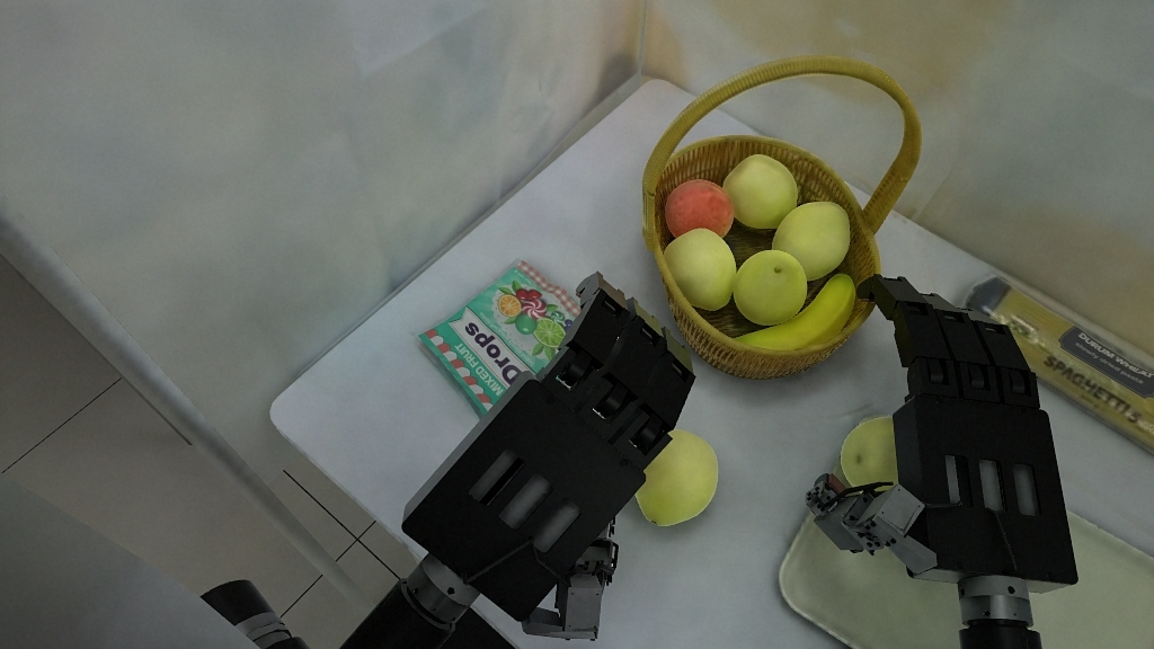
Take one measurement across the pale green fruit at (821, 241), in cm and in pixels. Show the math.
Physical size ~ 7.2 cm
Edges: (788, 212), (842, 259)
Size in the image = sqrt((842 - 788)**2 + (259 - 212)**2) = 72 px
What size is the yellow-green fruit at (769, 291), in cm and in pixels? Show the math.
Physical size ~ 7.4 cm
Edges: (769, 250), (769, 325)
Size in the image = 325 - 250 = 75 px
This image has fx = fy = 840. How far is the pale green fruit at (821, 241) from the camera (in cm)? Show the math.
Depth = focal length * physical size / size in the image = 840 * 7.2 / 72 = 84.0 cm
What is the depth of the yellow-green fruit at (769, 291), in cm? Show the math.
Depth = focal length * physical size / size in the image = 840 * 7.4 / 75 = 82.9 cm
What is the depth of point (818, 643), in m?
0.709
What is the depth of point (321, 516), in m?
1.523
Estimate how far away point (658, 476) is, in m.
0.715
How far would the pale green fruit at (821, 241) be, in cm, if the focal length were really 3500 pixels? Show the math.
Depth = focal length * physical size / size in the image = 3500 * 7.2 / 72 = 350.0 cm
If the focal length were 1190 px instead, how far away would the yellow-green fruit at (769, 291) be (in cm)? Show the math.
Depth = focal length * physical size / size in the image = 1190 * 7.4 / 75 = 117.4 cm
